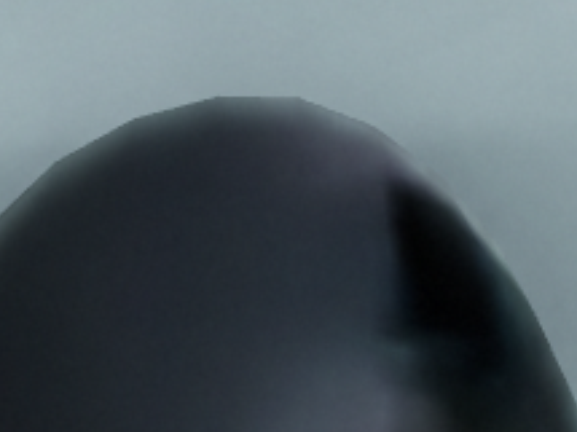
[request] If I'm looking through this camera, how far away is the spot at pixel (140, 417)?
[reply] 78 millimetres
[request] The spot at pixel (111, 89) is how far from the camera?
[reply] 143 millimetres
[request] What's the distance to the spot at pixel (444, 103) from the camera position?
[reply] 146 millimetres
